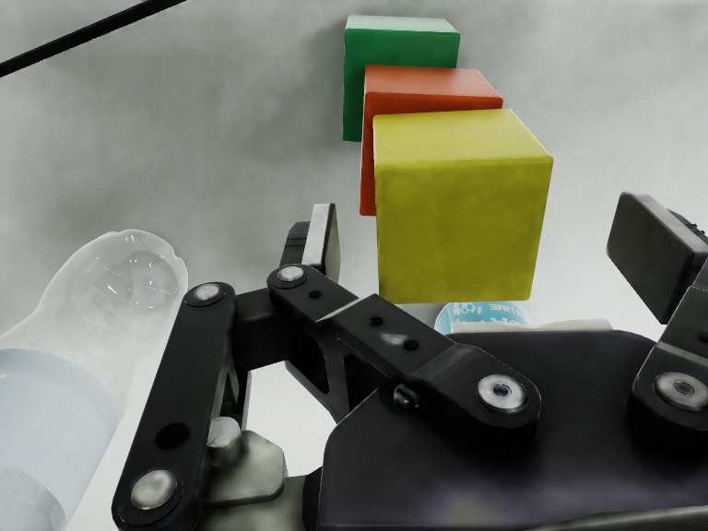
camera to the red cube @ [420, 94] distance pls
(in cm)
About 17.6 cm.

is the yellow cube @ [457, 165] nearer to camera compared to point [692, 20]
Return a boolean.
True

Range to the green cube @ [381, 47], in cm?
About 21.3 cm.

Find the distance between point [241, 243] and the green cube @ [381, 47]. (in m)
About 0.164 m.

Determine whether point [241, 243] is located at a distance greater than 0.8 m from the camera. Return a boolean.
False

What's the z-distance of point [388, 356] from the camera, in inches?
About 3.2 in.

